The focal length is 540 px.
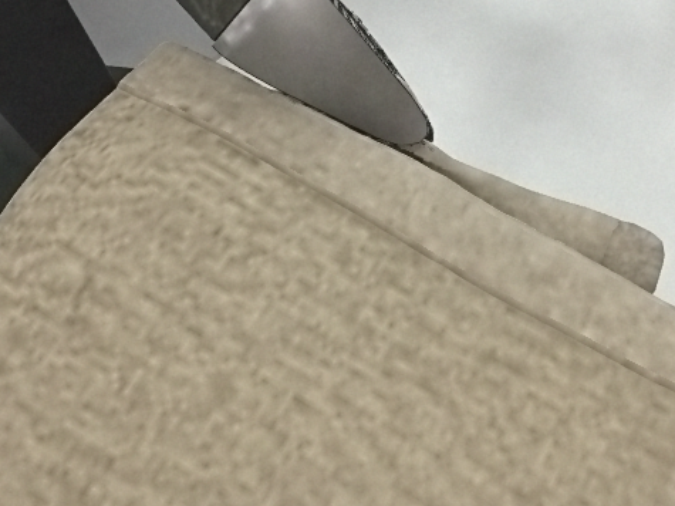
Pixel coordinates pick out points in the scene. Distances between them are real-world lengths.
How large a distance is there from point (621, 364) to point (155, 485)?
0.098 metres

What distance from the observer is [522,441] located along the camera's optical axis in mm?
111

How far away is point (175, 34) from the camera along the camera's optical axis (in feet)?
5.248

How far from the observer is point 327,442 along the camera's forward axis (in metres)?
0.120

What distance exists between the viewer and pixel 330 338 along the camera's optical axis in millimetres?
123

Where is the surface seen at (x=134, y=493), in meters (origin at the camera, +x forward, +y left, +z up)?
(0.125, 0.038, -0.046)

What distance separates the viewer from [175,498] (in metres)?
0.124

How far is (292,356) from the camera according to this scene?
12.4 centimetres

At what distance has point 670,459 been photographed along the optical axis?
10.5cm

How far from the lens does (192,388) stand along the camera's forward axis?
0.412 ft

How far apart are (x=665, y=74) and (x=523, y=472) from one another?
0.462 m

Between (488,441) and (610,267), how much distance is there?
49 mm

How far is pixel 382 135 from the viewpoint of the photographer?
141 mm

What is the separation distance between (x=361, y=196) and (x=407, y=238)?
0.048 ft

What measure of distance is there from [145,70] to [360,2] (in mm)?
408

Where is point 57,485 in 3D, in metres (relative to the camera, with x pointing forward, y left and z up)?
(0.127, 0.052, -0.044)

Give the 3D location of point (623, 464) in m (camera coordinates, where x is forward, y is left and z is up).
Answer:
(0.107, -0.059, -0.043)

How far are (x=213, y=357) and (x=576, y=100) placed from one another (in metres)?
0.409
